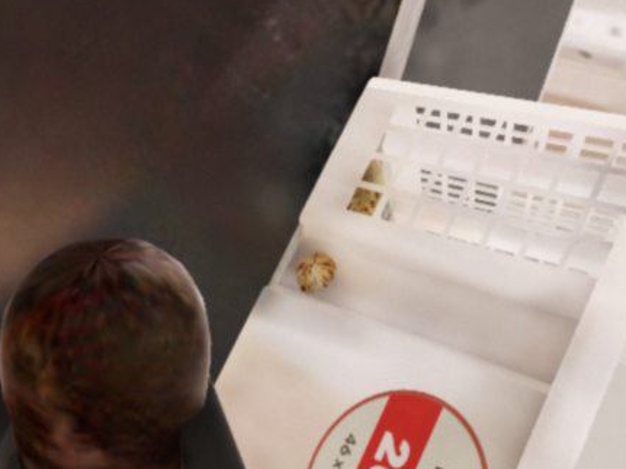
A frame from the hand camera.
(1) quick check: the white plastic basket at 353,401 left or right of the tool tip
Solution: right
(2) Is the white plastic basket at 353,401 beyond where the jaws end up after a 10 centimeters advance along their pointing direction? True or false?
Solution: True
